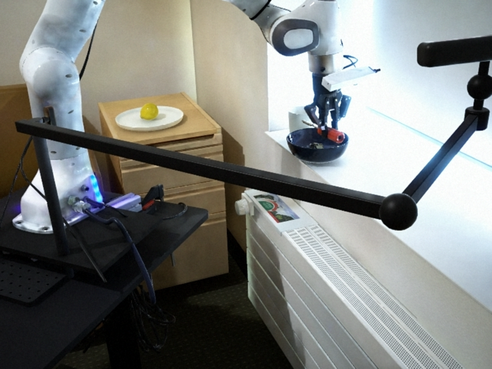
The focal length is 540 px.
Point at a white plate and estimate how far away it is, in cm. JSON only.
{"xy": [136, 123], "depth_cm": 208.4}
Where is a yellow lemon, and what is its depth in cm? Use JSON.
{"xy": [146, 113], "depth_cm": 208.3}
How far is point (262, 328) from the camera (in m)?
2.11
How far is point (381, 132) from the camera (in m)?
1.82
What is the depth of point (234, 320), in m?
2.16
